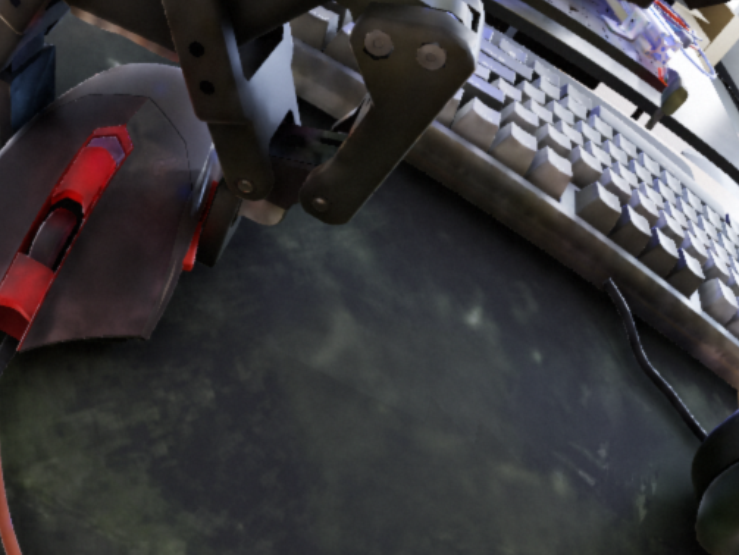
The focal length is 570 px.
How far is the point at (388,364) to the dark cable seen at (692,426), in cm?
about 15.7 cm
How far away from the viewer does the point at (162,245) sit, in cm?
about 14.2 cm
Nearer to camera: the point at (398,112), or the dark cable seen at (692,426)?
the point at (398,112)
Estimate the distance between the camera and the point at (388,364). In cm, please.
about 18.6 cm
